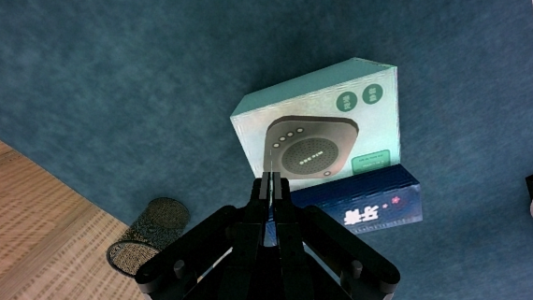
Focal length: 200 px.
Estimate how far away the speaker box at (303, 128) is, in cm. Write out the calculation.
Physical span ≈ 15.9 cm
Endpoints: (241, 144), (398, 105)
Apparent span = √((398 − 241)² + (144 − 105)²) = 162 px
Distance = focal length × physical span / apparent span = 200 × 15.9 / 162 = 19.6 cm
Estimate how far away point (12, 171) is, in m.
0.856
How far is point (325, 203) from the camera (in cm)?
20.3
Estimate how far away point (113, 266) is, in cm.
30.8
